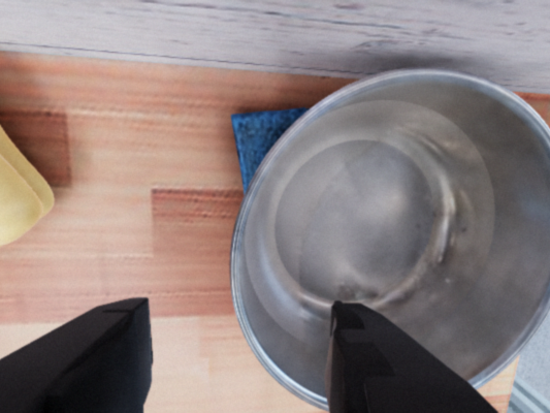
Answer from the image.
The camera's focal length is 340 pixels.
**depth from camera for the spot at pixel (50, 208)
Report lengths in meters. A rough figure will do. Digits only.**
0.12

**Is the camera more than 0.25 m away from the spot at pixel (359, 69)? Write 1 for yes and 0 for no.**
0

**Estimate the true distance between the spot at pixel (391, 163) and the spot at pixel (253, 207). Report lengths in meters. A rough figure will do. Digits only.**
0.07

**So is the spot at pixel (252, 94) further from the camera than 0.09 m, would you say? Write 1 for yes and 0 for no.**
1

